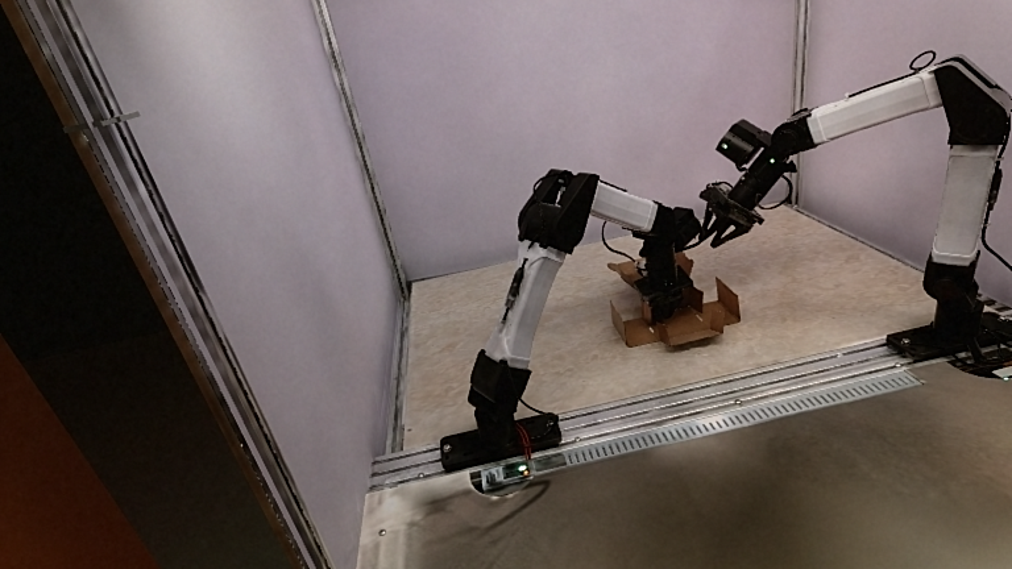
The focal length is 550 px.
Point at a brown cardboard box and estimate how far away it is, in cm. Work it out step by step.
Pixel: (634, 328)
Endpoints: (616, 329), (739, 301)
Span in pixels = sqrt((739 - 616)^2 + (329 - 301)^2) = 126 px
Actual span ≈ 25.1 cm
Depth = focal length * actual span / span in pixels = 550 * 25.1 / 126 = 109.6 cm
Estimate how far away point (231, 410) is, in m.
0.51
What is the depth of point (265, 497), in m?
0.57
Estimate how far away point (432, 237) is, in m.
1.60
